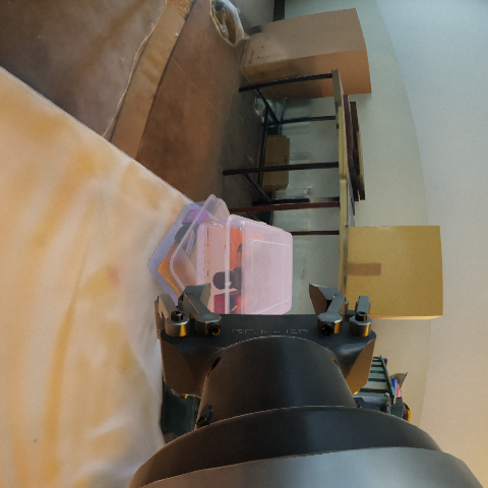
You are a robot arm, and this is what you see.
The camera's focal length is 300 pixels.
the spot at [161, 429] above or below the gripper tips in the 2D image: Below.
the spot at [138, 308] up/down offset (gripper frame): 31 millimetres down.
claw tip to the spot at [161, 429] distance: 204 millimetres.
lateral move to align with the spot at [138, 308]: 111 millimetres left.
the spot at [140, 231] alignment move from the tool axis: 109 millimetres left, 40 millimetres up.
